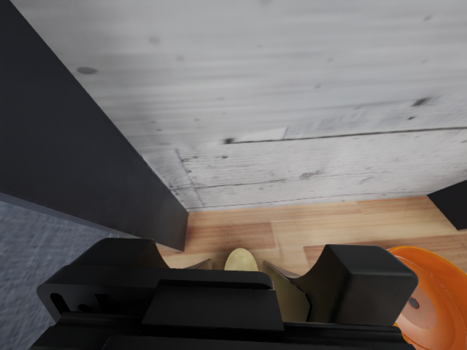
1. Please give the horizontal and the vertical move that line up the jaws with the spot at <287, 235>.
(a) right: 6 cm, then up: 1 cm
(b) left: 6 cm, then up: 1 cm
(a) right: 6 cm, then up: 1 cm
2. how far till the fingertips are even with the spot at <253, 243>
Roughly is fine.
2 cm
3. What is the depth value of the spot at <426, 242>?
(a) 30 cm
(b) 16 cm
(b) 16 cm
4. Is the spot at <426, 242> left or right of the gripper, and by how much?
(a) right: 22 cm
(b) left: 22 cm
(a) right: 22 cm
5. Quick check: fingertips to the spot at <287, 235>, along the approach axis, how far?
(a) 3 cm
(b) 2 cm
(a) 3 cm
6. Is the spot at <253, 243> within 0.82 cm of the gripper's line of approach?
(a) Yes
(b) No
(b) No
